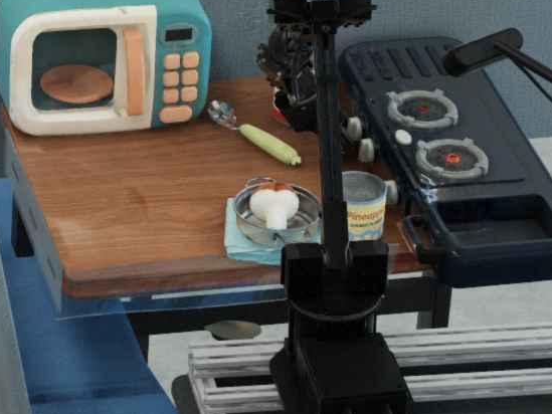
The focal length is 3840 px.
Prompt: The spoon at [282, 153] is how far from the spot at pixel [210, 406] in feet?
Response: 1.6 feet

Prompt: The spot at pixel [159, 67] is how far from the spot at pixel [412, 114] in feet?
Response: 1.0 feet

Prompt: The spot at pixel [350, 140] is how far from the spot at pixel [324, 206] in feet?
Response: 1.4 feet

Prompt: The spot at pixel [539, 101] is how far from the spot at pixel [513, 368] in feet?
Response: 2.1 feet

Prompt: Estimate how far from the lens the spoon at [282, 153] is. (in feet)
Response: 14.2 feet

